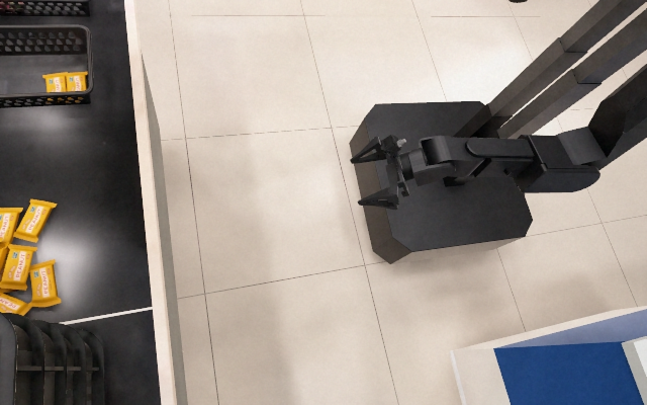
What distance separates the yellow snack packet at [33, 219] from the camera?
726 mm
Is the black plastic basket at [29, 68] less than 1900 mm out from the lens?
yes
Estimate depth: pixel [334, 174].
1814 mm
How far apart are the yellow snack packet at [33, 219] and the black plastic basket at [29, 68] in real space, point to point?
314 mm
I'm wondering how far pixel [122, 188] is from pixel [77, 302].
211 mm
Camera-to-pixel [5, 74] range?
811 mm
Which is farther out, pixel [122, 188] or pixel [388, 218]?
pixel [388, 218]
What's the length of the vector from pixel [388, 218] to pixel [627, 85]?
861 mm
